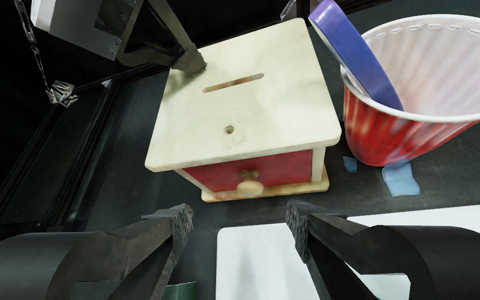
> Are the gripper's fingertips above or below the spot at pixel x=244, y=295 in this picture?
Above
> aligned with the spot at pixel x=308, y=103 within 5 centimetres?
No
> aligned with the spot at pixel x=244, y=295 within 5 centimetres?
No
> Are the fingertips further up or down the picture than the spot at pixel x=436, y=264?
Up
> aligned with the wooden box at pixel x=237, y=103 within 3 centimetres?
No
